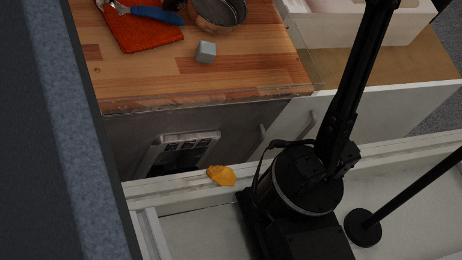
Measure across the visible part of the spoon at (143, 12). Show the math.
True span: about 13.0 cm
Edges: (96, 4), (182, 19)
Span in the image = sqrt((182 - 96)^2 + (19 - 4)^2) = 87 px
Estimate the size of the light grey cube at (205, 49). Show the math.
True span: about 3.3 cm
Edges: (203, 63), (208, 41)
Span in the image = sqrt((208 - 203)^2 + (63 - 41)^2) = 23 px
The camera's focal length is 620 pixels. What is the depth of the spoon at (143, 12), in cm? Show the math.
Depth = focal length * true span / span in the image = 620 * 13.0 / 87 = 92.6 cm
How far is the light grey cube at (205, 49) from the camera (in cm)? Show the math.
Depth = focal length * true span / span in the image = 620 * 3.3 / 23 = 89.0 cm
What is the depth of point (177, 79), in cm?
90.2
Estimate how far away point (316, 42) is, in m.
1.158
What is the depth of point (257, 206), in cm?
73.9
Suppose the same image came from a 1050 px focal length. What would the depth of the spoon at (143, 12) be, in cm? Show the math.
Depth = focal length * true span / span in the image = 1050 * 13.0 / 87 = 156.9 cm
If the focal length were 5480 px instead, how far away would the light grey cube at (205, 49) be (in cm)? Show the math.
Depth = focal length * true span / span in the image = 5480 * 3.3 / 23 = 786.3 cm
